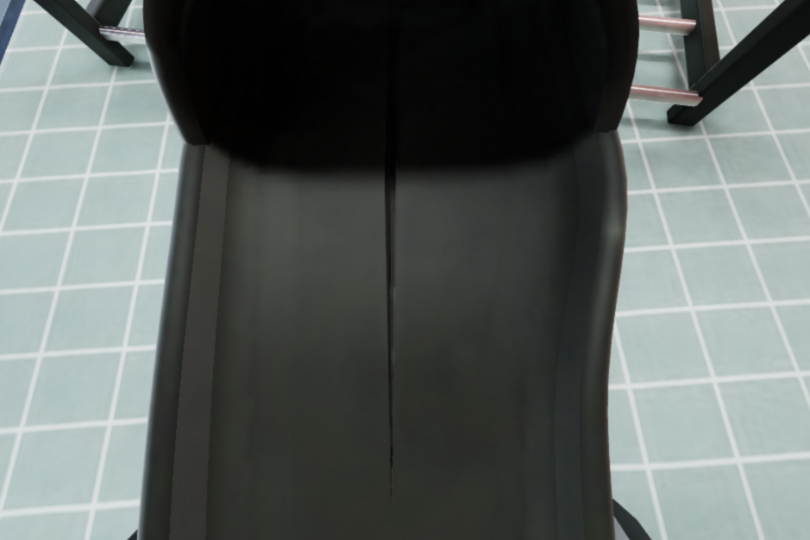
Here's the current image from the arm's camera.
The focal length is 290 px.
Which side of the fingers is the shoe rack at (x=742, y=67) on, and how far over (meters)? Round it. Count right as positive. 0.18
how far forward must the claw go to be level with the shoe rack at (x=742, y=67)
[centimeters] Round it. 10
